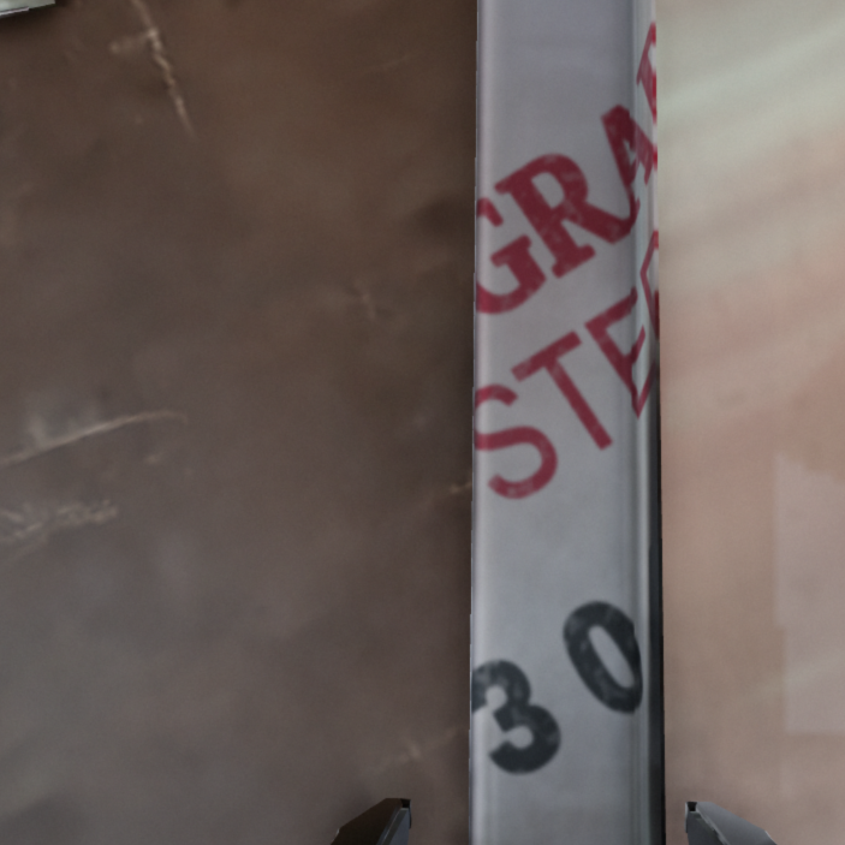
Operator: The gripper should point straight at point (x=154, y=817). How far must it move in each in-plane direction in inches? Answer in JSON. Count left and down as positive.
Robot: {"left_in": 3.0, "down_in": 0.5}
Operator: Estimate the distance from the fingertips to point (x=632, y=60). [inches] Answer in JSON.
Robot: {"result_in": 5.1}
